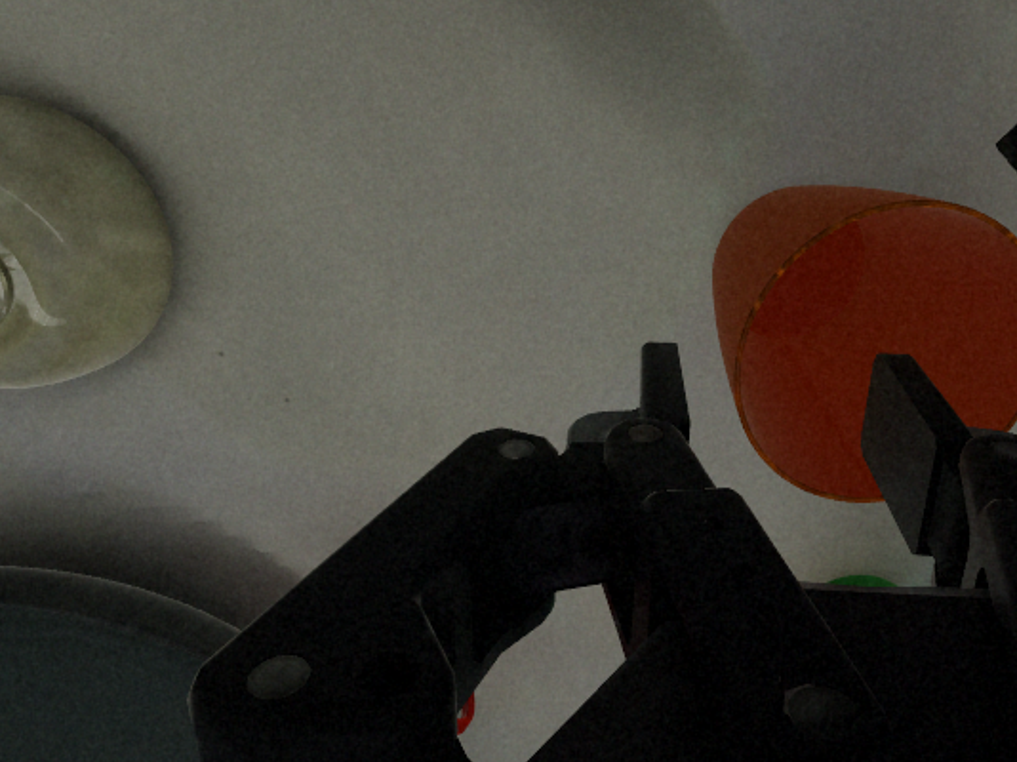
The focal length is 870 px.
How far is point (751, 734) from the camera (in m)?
0.073
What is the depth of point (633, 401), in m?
0.292
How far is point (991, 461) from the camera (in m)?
0.121
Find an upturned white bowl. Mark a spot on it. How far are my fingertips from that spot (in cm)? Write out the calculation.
Where the fingertips would meet: at (770, 391), depth ≈ 17.3 cm
Upturned white bowl: at (61, 296), depth ≈ 22.1 cm
Ahead = object depth - fingertip depth = 22.1 - 17.3 = 4.8 cm
Right of the fingertips ≈ -17.0 cm
Down from the fingertips ≈ -2.2 cm
Straight-line distance = √(ahead² + right² + down²) = √(4.8² + (-17.0)² + (-2.2)²) = 17.8 cm
